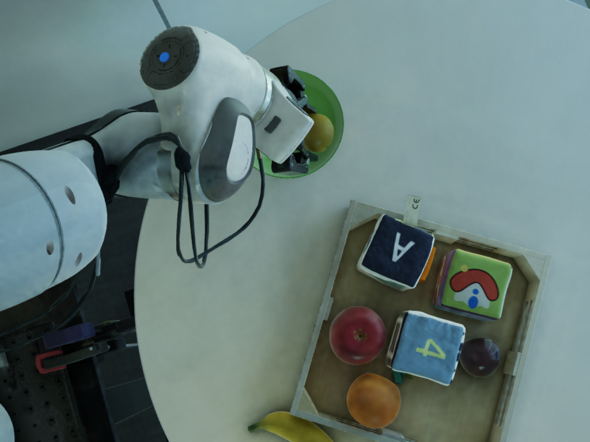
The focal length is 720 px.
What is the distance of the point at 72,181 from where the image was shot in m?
0.545

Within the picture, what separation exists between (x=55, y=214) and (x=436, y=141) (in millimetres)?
657

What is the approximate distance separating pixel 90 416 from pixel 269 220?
1.312ft

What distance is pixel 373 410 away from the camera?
0.918 meters

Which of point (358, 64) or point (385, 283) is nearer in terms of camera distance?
point (385, 283)

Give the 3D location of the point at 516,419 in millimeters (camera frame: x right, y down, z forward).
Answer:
(305, 273, 987)

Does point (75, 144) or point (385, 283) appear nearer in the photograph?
point (75, 144)

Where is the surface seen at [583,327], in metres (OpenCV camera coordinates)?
(0.403, 0.149, 1.002)

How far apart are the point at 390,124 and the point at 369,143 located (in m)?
0.043

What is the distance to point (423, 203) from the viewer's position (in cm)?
103.4

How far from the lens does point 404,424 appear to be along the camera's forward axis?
3.232ft

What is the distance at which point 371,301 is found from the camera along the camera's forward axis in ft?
3.315

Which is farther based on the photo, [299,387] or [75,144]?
[299,387]

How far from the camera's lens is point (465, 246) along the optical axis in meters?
1.018

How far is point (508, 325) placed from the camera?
1.000 metres

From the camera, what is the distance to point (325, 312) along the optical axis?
0.962 m

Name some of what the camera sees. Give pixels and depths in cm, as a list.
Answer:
- dark plum (479, 351): 95.0 cm
- orange fruit (378, 392): 92.5 cm
- red apple (359, 325): 93.6 cm
- colourful cube (480, 285): 92.8 cm

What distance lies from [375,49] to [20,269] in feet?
2.335
